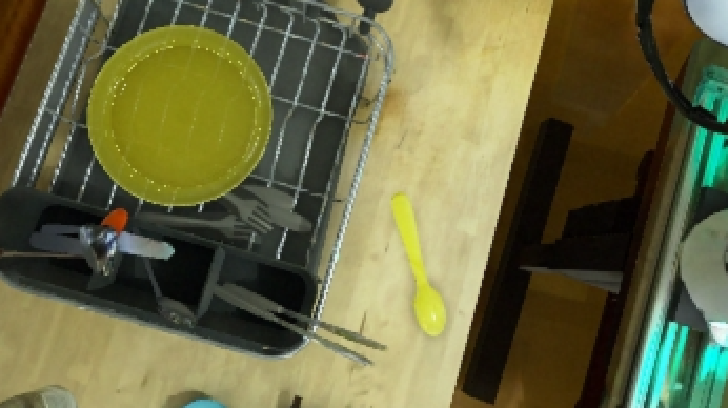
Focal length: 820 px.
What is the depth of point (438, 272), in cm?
93.2
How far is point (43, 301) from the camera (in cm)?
88.2
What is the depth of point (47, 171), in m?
0.908
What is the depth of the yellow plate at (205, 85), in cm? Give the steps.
Real span ≈ 18.4 cm
Edges: (88, 115), (271, 115)
Apparent span = 271 − 88 = 183 px
Depth = focal length × real span / apparent span = 820 × 18.4 / 183 = 82.4 cm
